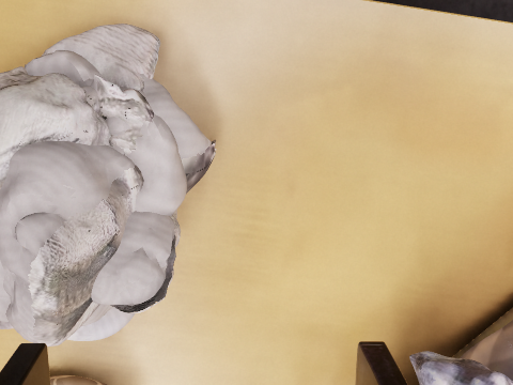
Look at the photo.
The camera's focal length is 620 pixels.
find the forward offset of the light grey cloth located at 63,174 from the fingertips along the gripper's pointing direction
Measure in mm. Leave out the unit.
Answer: 132
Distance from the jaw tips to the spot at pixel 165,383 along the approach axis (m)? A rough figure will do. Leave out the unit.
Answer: 0.25
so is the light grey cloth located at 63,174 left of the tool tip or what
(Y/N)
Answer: Y
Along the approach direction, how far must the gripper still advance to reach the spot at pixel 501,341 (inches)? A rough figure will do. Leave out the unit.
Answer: 8
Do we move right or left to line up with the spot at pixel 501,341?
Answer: right
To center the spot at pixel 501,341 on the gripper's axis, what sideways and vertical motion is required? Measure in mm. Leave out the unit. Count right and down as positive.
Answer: 191, 103
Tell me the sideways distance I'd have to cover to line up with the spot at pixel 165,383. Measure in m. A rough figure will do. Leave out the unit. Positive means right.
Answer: -0.04
